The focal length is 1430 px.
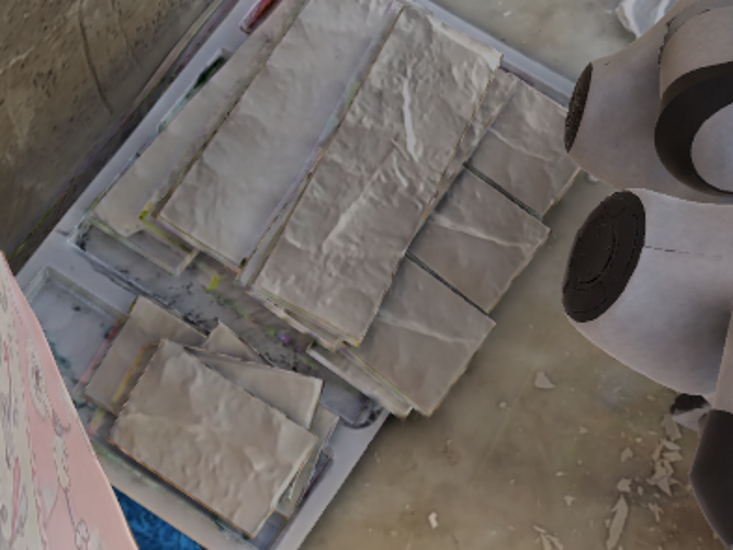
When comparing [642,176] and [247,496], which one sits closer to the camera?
[642,176]

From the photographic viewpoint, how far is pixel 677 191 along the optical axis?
41.04 inches

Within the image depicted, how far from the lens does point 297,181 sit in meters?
1.231

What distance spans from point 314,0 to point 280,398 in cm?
37.3

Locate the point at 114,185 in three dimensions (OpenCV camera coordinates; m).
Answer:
(-0.223, -0.079, 1.260)

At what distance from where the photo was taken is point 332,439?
119.4 cm

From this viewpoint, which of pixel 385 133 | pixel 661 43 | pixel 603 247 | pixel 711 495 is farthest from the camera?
pixel 385 133

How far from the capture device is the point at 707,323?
0.690 meters

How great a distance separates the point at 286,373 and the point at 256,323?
8.1cm

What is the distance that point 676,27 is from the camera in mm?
993

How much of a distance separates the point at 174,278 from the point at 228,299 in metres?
0.052

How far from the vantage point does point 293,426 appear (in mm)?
1161

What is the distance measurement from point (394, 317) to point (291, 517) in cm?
18.7

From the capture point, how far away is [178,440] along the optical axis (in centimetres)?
115.7

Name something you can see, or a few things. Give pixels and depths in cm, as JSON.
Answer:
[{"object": "rectangular tile", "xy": [332, 217], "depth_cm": 119.8}, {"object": "square tile", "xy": [519, 155], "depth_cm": 126.8}]

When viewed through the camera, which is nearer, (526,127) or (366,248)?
(366,248)

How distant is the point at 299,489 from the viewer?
1170mm

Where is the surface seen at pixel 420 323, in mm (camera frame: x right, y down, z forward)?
(46, 41, 1210)
